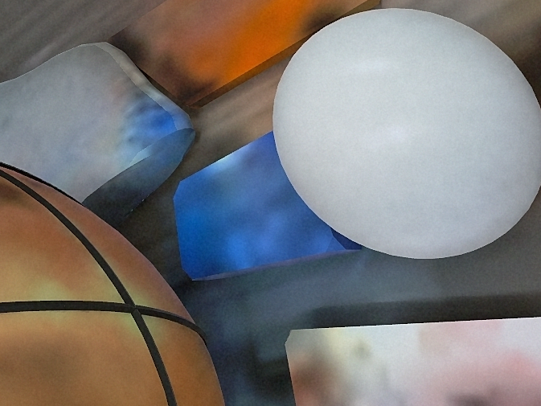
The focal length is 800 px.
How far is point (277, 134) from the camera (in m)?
0.152
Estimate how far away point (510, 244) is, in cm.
15.5
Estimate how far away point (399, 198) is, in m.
0.136
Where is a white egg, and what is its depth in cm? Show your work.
Location: (366, 134)
Endpoints: (281, 76), (538, 190)
Size in the image = √((538 − 281)² + (190 − 76)²) = 281 px
Actual size ≈ 4.9 cm
Depth = focal length × actual size / size in the image = 800 × 4.9 / 281 = 14.0 cm
